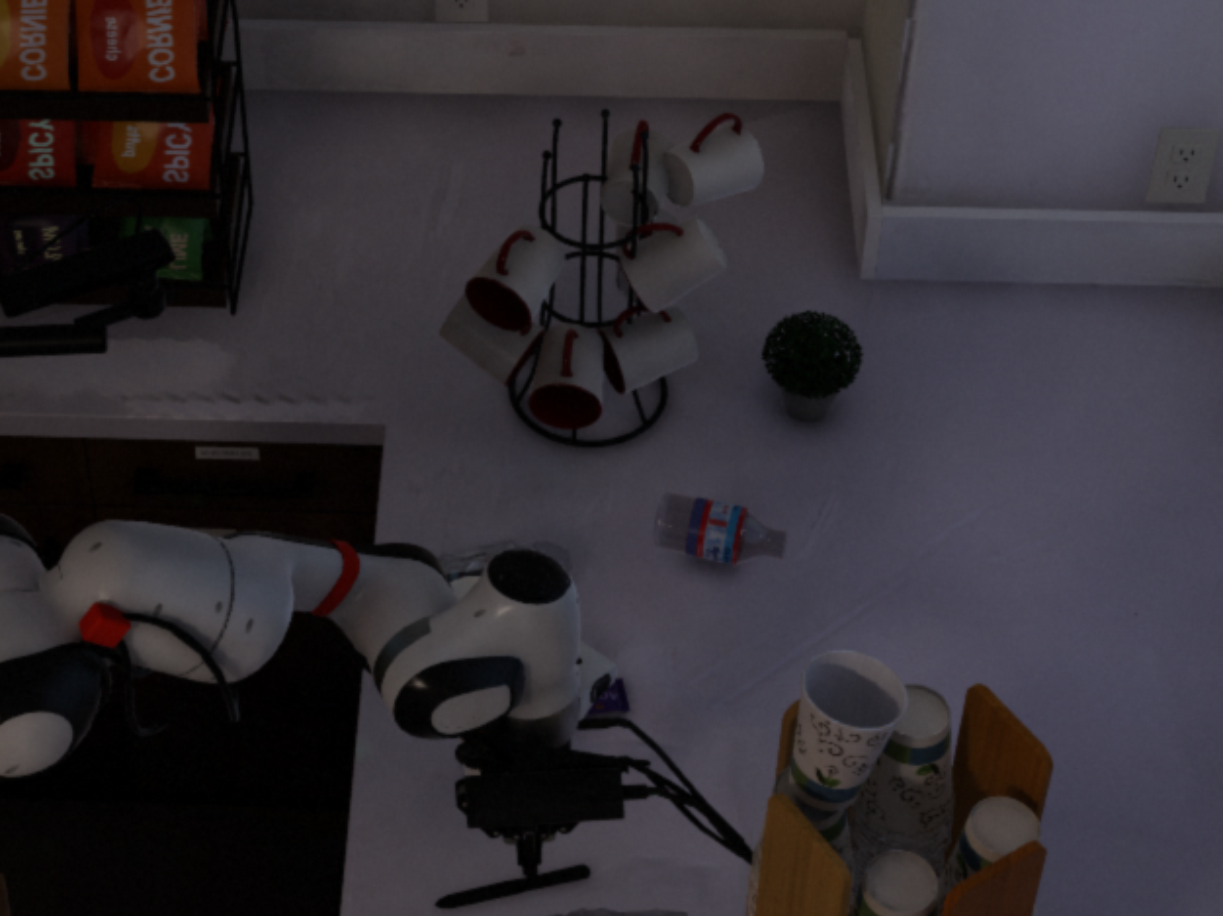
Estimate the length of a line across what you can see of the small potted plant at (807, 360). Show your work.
Actual size ≈ 11.0 cm
Endpoints: (781, 395), (839, 320)
Apparent size = sqrt((839 - 781)^2 + (395 - 320)^2) = 95 px
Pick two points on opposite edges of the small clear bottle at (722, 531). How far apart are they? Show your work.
Actual size ≈ 14.4 cm
Endpoints: (654, 518), (785, 544)
Apparent size = sqrt((785 - 654)^2 + (544 - 518)^2) = 134 px
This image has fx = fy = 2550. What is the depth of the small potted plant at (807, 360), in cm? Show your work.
Depth = focal length * actual size / apparent size = 2550 * 11.0 / 95 = 295.3 cm
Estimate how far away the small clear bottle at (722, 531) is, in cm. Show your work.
Depth = focal length * actual size / apparent size = 2550 * 14.4 / 134 = 274.0 cm
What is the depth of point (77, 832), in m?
3.568
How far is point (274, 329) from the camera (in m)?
3.088
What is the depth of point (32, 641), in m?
1.850
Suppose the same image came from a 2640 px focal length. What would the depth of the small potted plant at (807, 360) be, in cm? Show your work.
Depth = focal length * actual size / apparent size = 2640 * 11.0 / 95 = 305.7 cm
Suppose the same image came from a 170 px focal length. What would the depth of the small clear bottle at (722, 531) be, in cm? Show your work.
Depth = focal length * actual size / apparent size = 170 * 14.4 / 134 = 18.3 cm
